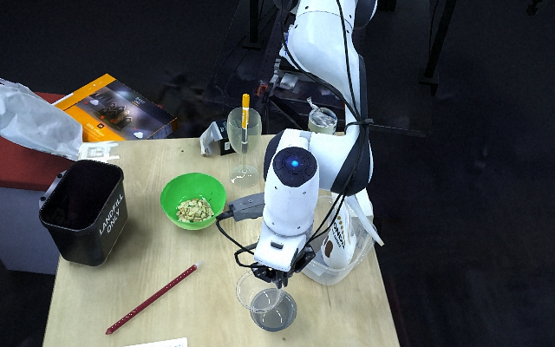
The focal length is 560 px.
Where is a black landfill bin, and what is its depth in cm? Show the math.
Position in the image: (101, 196)
Endpoints: (60, 253), (108, 163)
Size in pixels = √((108 - 60)² + (253 - 163)²) = 102 px
True size ≈ 22.2 cm
Distance = focal length × true size / size in pixels = 560 × 22.2 / 102 = 121.9 cm
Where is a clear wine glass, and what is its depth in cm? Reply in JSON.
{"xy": [240, 144], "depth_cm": 132.6}
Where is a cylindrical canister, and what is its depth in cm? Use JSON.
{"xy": [327, 121], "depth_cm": 134.1}
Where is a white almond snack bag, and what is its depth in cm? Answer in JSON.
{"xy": [334, 243], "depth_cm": 124.7}
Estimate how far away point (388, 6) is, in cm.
195.6
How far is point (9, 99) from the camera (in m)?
1.51
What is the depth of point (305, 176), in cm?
85.5
